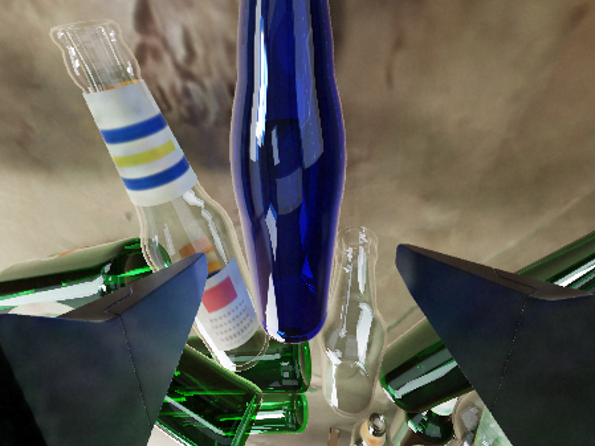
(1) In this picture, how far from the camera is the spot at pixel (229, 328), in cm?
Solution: 20 cm
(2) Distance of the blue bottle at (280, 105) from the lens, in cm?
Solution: 9 cm
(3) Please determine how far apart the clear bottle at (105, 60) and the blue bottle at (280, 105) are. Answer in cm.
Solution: 8 cm
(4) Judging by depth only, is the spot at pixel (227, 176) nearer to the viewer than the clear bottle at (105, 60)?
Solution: no
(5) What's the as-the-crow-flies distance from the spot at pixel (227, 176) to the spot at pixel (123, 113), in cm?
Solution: 8 cm
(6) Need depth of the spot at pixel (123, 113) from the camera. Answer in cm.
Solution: 11 cm
